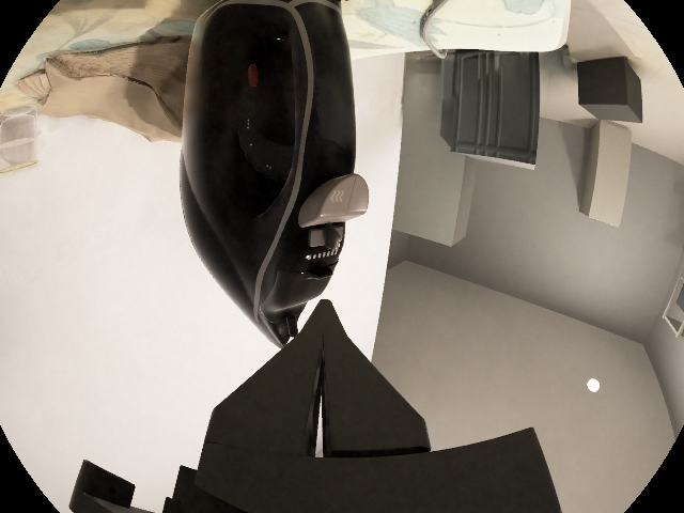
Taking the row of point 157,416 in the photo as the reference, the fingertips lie above it.
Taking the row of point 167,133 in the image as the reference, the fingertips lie below it.
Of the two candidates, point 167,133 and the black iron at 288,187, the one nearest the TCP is the black iron at 288,187.
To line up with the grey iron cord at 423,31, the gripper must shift right.
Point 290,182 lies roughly 6.9 cm from the fingertips.
